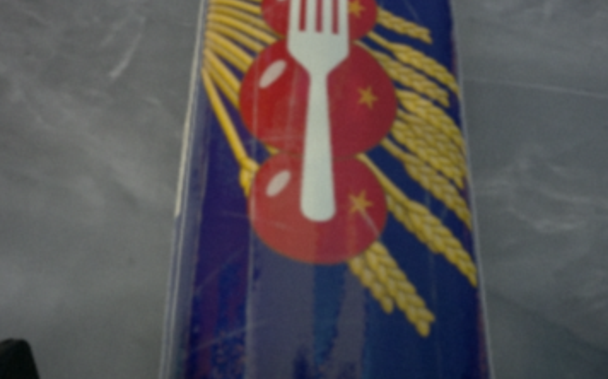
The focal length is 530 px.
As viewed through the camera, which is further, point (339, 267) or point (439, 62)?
point (439, 62)

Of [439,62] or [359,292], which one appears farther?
[439,62]

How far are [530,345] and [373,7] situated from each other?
94mm

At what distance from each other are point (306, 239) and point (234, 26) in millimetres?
60

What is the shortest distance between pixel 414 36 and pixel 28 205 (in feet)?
0.380

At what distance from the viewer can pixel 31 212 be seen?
0.152 m

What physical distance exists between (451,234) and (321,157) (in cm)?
3.0

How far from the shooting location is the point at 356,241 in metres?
0.099

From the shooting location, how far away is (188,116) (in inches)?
5.08

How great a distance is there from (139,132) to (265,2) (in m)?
0.060

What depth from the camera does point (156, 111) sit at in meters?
0.167

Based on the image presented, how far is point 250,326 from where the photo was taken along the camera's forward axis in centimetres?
9.3

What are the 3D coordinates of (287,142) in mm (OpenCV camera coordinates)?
(-3, -10, 109)

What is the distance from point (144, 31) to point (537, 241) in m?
0.141

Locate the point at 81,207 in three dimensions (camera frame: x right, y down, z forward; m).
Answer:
(-0.063, 0.005, 0.153)

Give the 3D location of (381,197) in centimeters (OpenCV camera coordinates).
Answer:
(1.5, 0.2, 10.4)

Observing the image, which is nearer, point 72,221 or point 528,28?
point 72,221

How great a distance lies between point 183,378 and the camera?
3.74 inches

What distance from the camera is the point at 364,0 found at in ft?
0.427

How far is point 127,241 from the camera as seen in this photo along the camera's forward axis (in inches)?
5.80

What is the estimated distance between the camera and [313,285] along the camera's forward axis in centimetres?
9.4

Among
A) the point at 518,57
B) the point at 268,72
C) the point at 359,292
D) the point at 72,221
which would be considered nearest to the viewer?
the point at 359,292

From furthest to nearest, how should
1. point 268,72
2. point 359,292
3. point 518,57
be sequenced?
point 518,57 → point 268,72 → point 359,292
